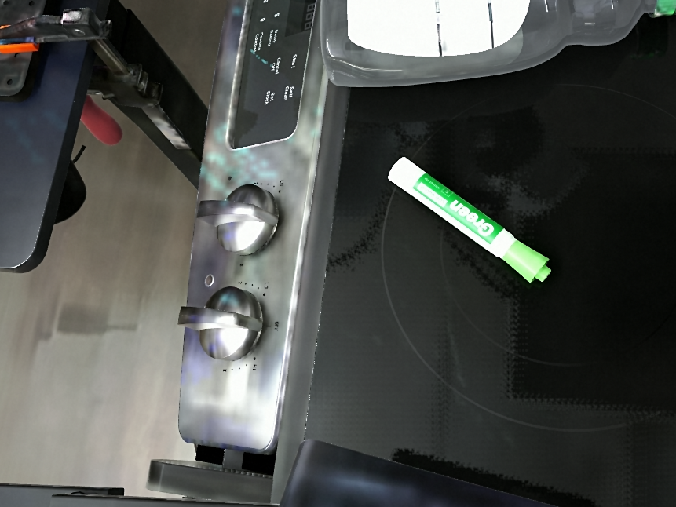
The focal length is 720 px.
Q: i need the depth for the spot at pixel (76, 20)
In inches, please. Reply in plain English.
A: Estimated at 22.5 inches.
Q: i need the depth for the clear bottle near (478, 41)
In inches, please. Reply in plain English.
A: Estimated at 18.2 inches.
Q: i need the depth for the spot at pixel (196, 177)
In inches, please. Reply in plain English.
A: Estimated at 45.2 inches.
Q: i need the depth for the stove knob near (247, 232)
In inches, please. Reply in plain English.
A: Estimated at 19.8 inches.
